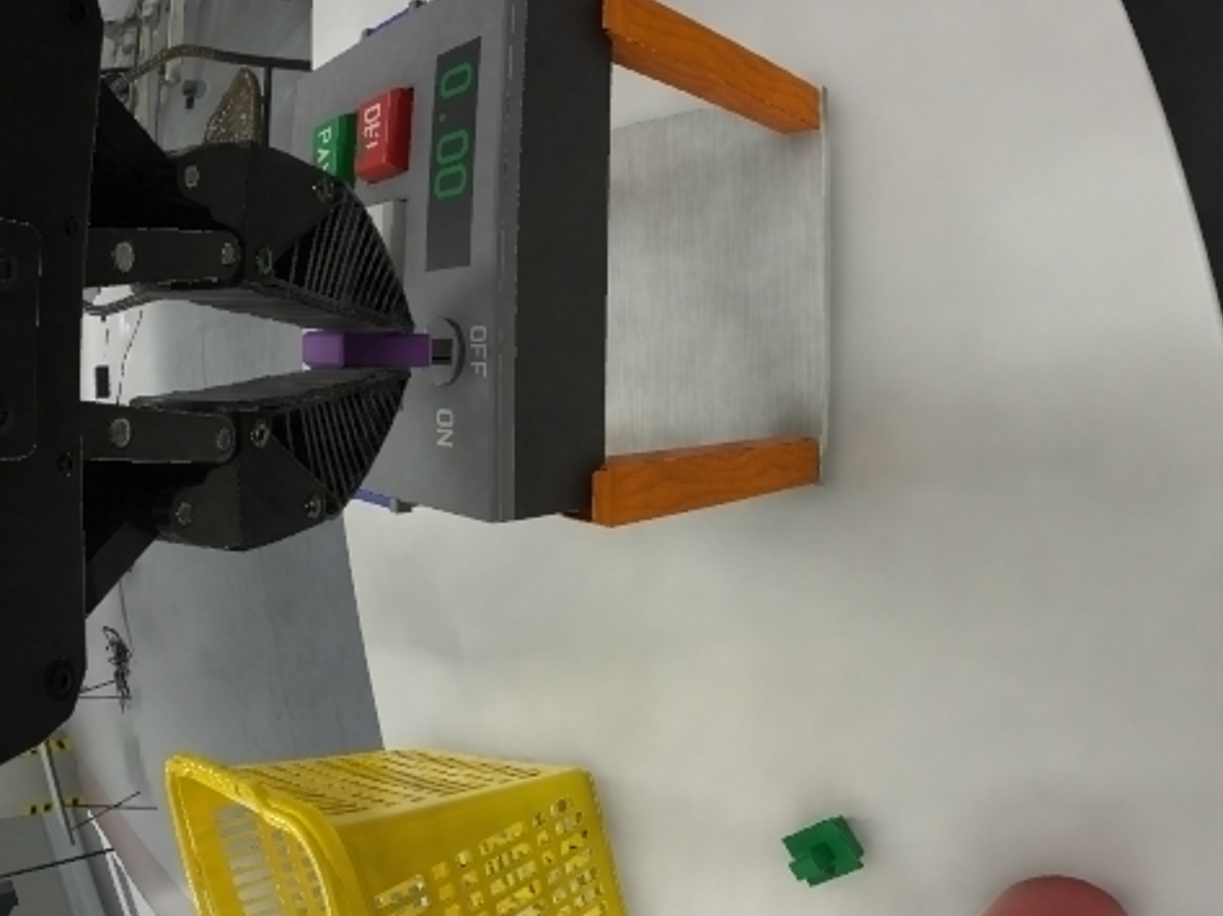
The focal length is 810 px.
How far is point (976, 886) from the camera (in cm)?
28.1
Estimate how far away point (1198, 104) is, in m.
0.523
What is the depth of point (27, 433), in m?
0.059
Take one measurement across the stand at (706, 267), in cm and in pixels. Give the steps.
Actual size: about 16.6 cm
Edges: (693, 509), (719, 33)
Size in the image = sqrt((719 - 693)^2 + (509 - 33)^2) = 477 px
